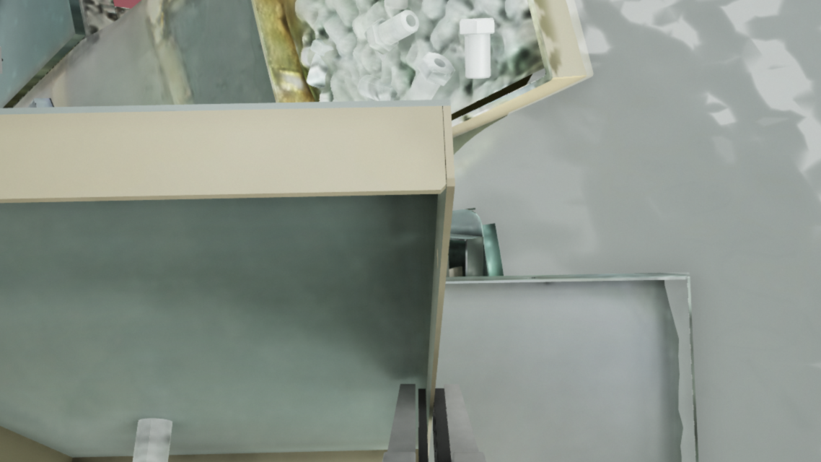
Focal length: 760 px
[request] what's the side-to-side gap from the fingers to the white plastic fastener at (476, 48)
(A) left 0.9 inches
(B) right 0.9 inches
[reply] (B)
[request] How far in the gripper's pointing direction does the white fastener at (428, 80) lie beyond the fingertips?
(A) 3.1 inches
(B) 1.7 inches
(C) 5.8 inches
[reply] (C)
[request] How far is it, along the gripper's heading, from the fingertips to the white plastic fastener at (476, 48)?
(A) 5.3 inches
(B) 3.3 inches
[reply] (A)
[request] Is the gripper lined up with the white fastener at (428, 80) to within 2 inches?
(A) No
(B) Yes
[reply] (A)
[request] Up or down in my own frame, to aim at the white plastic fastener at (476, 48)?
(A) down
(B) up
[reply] (B)
